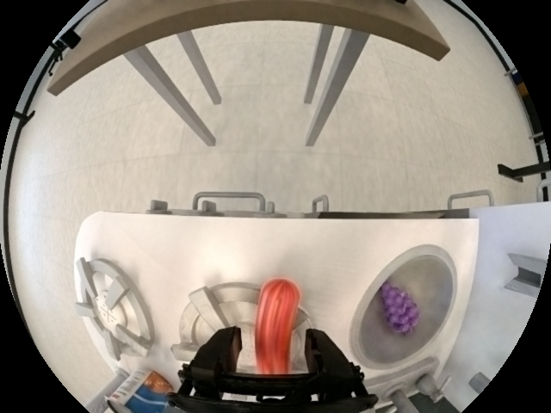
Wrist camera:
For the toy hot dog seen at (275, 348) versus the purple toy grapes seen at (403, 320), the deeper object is the purple toy grapes.
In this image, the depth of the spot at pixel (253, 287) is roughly 14.4 centimeters.
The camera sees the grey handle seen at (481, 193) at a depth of 17.6 centimeters.
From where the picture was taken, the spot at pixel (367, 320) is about 19.7 centimeters away.
